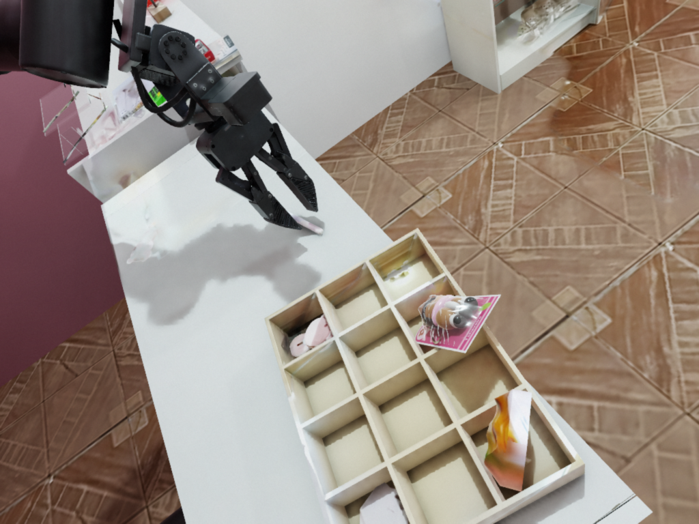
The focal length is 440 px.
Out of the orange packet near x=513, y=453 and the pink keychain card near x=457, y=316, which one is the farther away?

the pink keychain card

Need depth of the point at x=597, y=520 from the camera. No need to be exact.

about 37cm

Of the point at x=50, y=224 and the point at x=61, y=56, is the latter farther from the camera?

no

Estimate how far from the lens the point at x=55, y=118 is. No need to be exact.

about 88cm

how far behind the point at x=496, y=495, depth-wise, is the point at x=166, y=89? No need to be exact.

about 18cm

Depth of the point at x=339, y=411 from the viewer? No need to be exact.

about 45cm

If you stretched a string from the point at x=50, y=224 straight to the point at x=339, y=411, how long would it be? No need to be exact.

about 192cm

